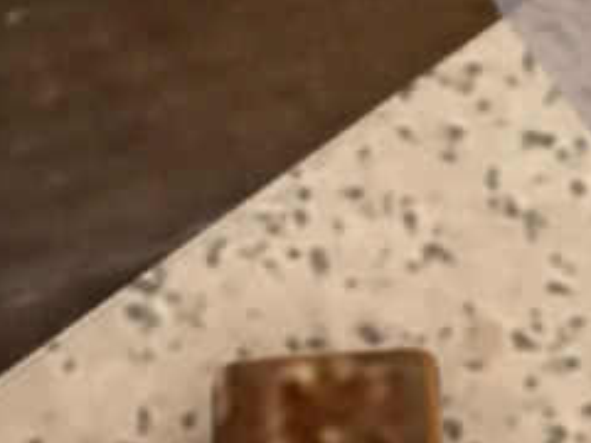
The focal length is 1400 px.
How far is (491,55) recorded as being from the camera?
0.738 feet

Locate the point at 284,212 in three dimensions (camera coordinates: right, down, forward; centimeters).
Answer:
(-0.2, -0.1, 21.4)

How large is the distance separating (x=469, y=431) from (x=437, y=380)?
0.101 feet

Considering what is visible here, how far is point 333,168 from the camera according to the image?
0.711ft

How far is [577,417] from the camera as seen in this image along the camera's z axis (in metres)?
0.203

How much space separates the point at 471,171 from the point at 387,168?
1.3 centimetres

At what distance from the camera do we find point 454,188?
21.6 cm

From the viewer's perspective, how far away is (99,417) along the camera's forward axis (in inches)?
7.90

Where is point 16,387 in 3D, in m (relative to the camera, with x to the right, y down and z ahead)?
(-0.041, 0.024, 0.202)

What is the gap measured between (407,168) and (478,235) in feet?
0.050

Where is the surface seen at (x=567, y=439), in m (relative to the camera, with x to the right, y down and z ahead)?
(0.039, 0.032, 0.202)

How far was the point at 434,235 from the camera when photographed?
213mm

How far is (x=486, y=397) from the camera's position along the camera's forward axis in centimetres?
20.4

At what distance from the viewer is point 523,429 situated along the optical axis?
0.663ft

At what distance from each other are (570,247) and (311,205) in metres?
0.040

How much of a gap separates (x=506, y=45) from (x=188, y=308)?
6.7cm

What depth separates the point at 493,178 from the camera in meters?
0.217

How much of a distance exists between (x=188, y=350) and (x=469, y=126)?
5.7 centimetres
